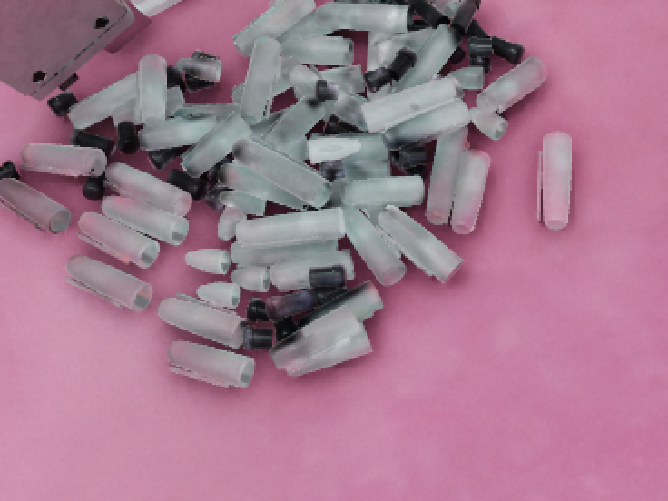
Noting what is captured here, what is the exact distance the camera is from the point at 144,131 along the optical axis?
445mm

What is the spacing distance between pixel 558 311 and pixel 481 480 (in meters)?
0.067

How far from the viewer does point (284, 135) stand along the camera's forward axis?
16.95 inches

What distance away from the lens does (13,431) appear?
15.92 inches

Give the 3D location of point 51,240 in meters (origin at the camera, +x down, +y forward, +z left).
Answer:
(-0.004, 0.446, 0.106)

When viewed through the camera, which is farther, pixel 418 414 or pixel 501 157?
pixel 501 157

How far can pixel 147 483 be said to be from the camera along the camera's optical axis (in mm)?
386

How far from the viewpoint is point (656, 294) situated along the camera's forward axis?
394 millimetres

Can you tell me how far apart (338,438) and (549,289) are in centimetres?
9.0

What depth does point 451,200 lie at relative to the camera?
1.377ft

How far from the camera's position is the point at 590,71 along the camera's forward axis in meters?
0.451

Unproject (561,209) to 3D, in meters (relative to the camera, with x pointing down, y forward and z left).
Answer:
(-0.015, 0.408, -0.081)

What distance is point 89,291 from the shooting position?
1.388ft

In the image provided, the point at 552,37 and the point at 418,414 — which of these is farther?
the point at 552,37

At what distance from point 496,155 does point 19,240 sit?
0.184 m

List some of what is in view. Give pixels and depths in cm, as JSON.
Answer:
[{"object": "loose pen cap", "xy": [284, 131], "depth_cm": 43.1}]

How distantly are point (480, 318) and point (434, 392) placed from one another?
32mm
